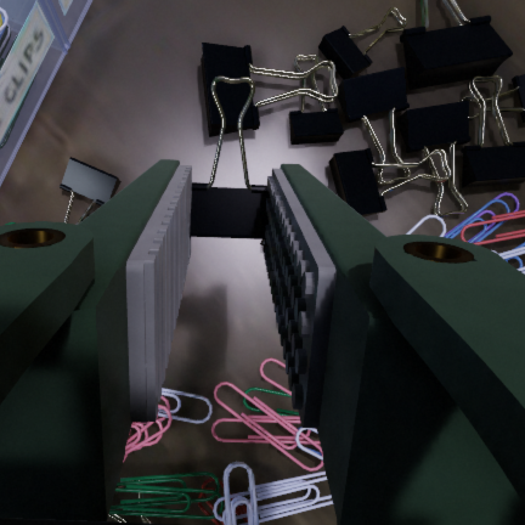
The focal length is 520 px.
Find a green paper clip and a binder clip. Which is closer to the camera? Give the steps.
Green paper clip: pixel (142, 481), depth ≈ 18.1 cm
Binder clip: pixel (252, 216), depth ≈ 12.1 cm
Depths: 12.1 < 18.1
Closer: binder clip
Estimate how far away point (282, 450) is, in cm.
18.7
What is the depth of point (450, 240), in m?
0.05
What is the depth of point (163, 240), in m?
0.07
